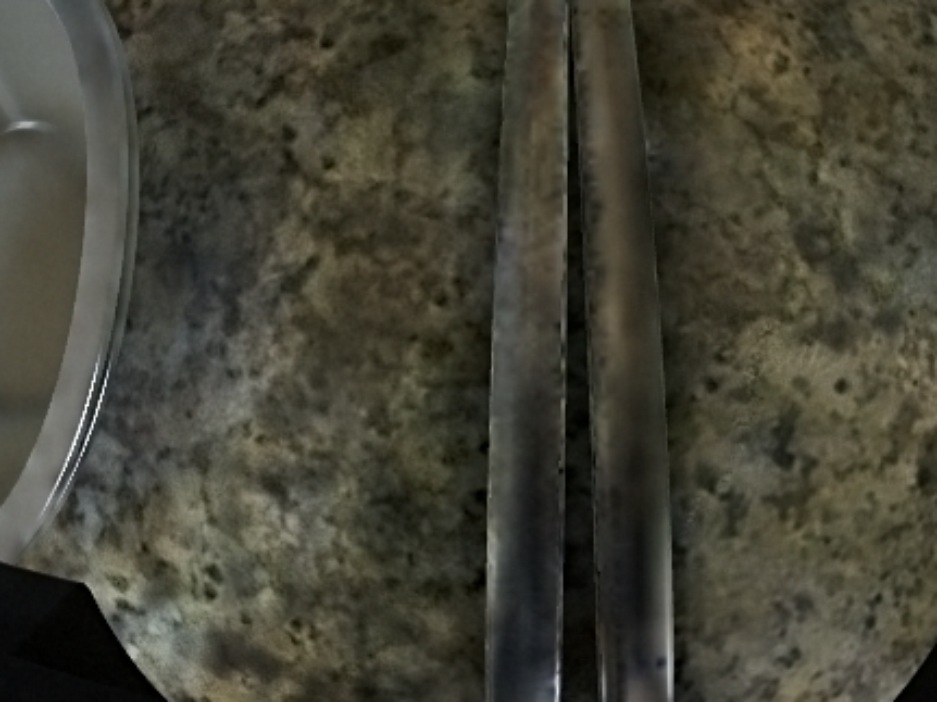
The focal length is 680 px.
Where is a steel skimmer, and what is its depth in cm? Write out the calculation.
Location: (631, 683)
Edges: (584, 305), (658, 302)
Size in pixels = sqrt((658 - 584)**2 + (305 - 302)**2) = 74 px
Physical size ~ 1.4 cm
Depth = focal length * physical size / size in pixels = 680 * 1.4 / 74 = 12.9 cm
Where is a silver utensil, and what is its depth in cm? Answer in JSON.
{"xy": [520, 520], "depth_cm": 12.6}
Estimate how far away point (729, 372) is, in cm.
14.3
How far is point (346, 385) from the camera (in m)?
0.141
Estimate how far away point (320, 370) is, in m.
0.141
